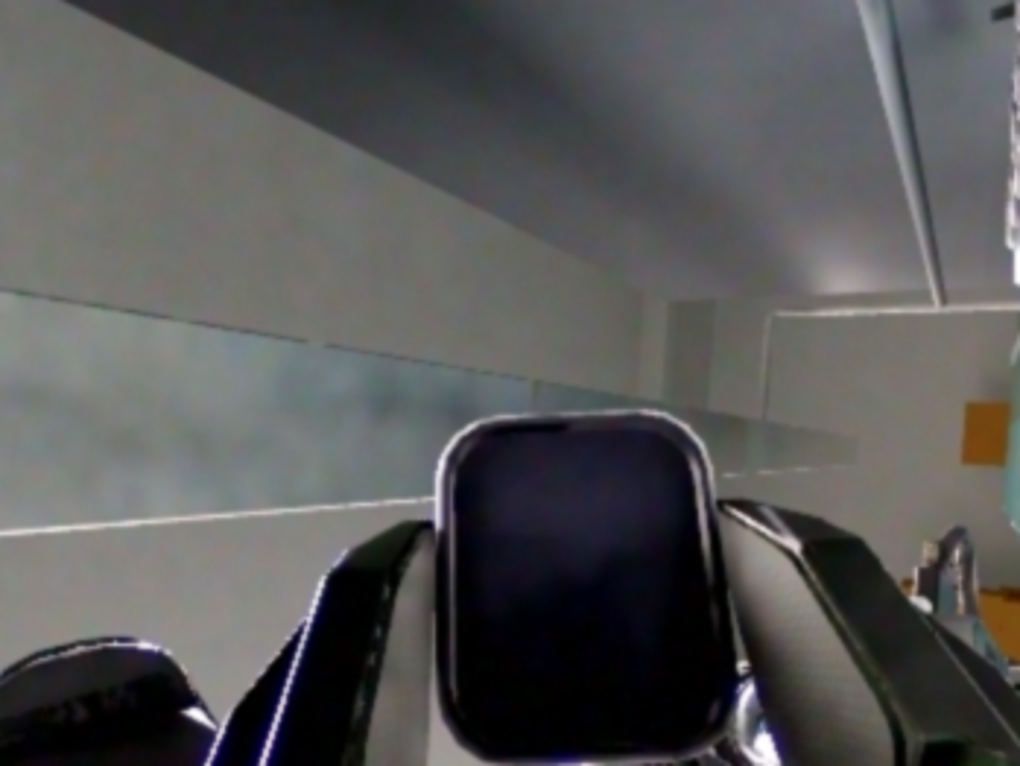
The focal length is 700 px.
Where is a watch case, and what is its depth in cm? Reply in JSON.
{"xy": [600, 539], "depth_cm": 10.2}
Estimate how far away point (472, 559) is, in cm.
10.1
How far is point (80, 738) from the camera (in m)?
0.315
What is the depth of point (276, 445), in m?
0.697
